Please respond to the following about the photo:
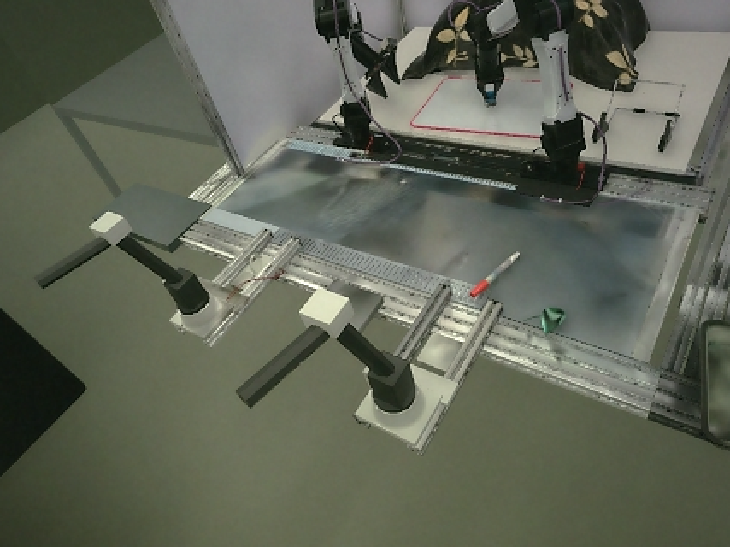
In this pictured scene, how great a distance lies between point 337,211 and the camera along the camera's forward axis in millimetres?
1419

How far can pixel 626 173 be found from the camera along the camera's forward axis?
1.304 meters

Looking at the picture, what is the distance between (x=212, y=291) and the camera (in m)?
1.247

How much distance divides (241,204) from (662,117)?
117.4 centimetres

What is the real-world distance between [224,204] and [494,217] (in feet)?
2.605

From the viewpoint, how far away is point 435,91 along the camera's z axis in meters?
1.741

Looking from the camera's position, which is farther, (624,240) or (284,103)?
(284,103)

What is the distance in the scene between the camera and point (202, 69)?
4.732 ft

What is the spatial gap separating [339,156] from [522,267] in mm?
713

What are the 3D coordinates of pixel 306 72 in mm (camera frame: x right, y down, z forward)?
(-201, -690, 1785)

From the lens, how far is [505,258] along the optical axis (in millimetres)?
1174

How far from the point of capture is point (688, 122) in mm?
1369

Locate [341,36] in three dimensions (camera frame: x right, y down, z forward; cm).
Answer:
(-6.4, -62.5, 137.5)

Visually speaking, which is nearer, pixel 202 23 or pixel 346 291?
pixel 346 291

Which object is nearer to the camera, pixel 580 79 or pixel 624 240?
pixel 624 240

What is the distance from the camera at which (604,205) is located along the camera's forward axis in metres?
1.223

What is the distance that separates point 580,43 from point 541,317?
3.175 ft
